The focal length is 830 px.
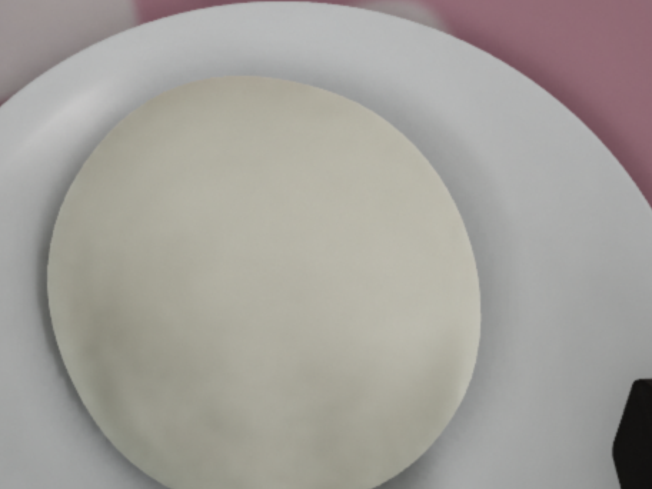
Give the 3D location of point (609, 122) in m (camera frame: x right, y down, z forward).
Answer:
(0.067, -0.029, 0.201)

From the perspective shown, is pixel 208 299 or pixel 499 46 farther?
pixel 499 46

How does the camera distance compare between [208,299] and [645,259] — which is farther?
[645,259]

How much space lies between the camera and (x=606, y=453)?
0.523ft

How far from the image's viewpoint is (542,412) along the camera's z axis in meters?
0.166

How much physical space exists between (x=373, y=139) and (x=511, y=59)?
7.0cm

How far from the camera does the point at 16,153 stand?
0.171 meters

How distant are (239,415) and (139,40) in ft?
0.297

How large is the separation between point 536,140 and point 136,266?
0.092m

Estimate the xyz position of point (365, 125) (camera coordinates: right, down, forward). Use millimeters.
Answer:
(7, -22, 155)

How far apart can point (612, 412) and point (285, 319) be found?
7.1cm

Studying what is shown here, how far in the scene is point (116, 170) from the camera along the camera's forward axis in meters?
0.147

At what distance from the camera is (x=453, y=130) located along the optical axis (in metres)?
0.185

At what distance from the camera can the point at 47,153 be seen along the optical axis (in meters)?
0.174

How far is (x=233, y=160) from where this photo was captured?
0.142m

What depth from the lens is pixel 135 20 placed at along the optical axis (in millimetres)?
203

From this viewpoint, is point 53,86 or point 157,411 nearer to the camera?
point 157,411
